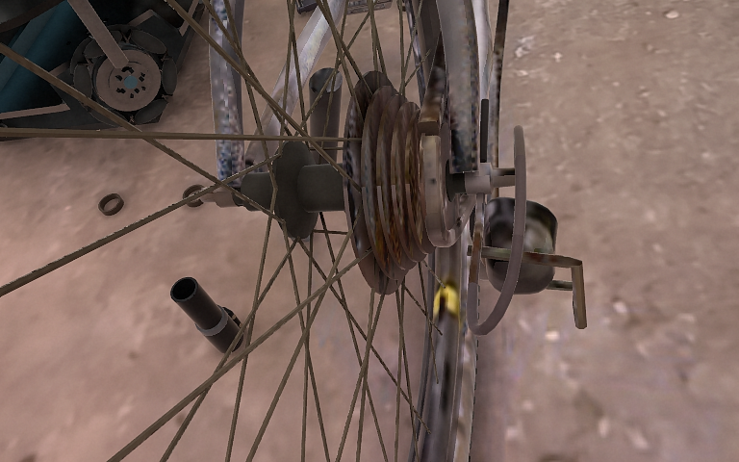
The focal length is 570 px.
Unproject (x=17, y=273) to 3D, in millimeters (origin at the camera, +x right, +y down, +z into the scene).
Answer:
(-485, 59, 784)

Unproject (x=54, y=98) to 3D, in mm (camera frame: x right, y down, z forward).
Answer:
(-418, -175, 753)

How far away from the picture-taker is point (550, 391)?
0.544 metres

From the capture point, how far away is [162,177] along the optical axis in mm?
836

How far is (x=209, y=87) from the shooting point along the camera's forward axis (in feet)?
3.094

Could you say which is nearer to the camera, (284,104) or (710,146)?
(284,104)

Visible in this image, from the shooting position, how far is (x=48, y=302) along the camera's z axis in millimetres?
741

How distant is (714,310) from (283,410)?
0.440 metres

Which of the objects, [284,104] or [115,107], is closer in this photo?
[284,104]

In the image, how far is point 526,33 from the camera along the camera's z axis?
83.3cm

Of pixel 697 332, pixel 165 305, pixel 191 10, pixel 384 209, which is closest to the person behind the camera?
pixel 384 209

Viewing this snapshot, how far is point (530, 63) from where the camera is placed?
0.799 metres

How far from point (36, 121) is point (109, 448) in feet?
2.007

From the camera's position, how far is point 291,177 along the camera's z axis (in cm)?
29.8

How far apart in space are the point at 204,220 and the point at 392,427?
1.273 ft

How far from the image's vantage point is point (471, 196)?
1.092 ft

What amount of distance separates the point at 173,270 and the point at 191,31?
0.507 metres

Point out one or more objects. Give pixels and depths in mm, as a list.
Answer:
- dark stem extender tube (227, 328): 612 mm
